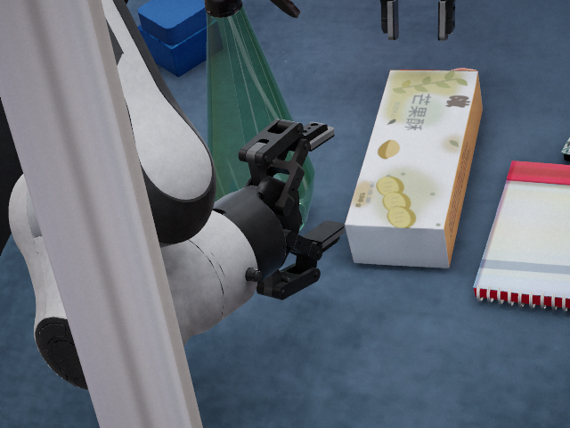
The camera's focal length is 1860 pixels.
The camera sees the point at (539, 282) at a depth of 1.65 meters.
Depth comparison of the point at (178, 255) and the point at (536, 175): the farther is the point at (536, 175).
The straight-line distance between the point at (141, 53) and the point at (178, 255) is 0.17 meters.
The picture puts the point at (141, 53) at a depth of 1.37 meters.
